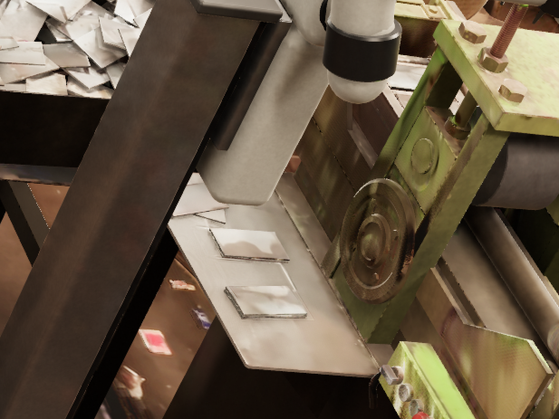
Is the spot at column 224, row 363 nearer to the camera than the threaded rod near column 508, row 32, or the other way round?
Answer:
threaded rod near column 508, row 32
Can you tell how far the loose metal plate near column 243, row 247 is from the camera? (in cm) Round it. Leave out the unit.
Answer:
404
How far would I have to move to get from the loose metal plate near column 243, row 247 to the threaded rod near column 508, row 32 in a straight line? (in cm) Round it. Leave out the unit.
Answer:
54
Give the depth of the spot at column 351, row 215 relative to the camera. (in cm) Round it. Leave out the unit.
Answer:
403
